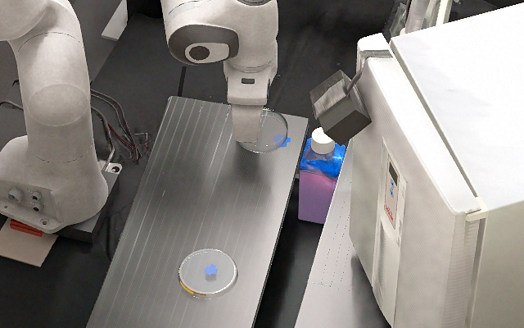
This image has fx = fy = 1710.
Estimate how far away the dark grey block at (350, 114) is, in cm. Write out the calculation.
Actual span ≈ 7.4 cm
Edge pixels: (327, 135), (364, 102)
Span in the image = √((364 - 327)² + (135 - 102)²) = 50 px
Distance from the camera = focal length × actual span / span in the image = 1710 × 7.4 / 50 = 253.1 cm
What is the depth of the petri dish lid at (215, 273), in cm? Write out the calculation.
Actual span ≈ 9.6 cm
Edge pixels: (177, 273), (238, 273)
Span in the image = 238 - 177 = 61 px
Distance from the camera = focal length × actual span / span in the image = 1710 × 9.6 / 61 = 269.1 cm
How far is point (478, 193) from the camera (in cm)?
223.5
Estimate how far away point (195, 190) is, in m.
2.853
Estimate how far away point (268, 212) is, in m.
2.820
